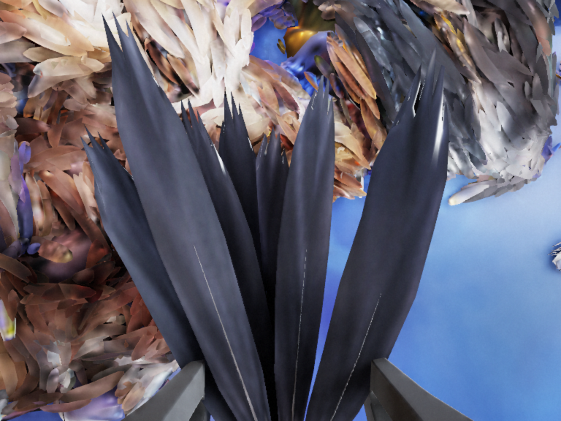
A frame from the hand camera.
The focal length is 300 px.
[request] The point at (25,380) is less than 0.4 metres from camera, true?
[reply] Yes.
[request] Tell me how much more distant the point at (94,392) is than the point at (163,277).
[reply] 0.072 metres.
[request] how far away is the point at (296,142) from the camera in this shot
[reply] 0.115 metres.
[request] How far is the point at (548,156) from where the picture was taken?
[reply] 0.211 metres.
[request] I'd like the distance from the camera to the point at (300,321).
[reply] 0.105 metres.
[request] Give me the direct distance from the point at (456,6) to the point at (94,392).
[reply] 0.311 metres.
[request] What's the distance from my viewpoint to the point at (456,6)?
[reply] 0.185 metres.
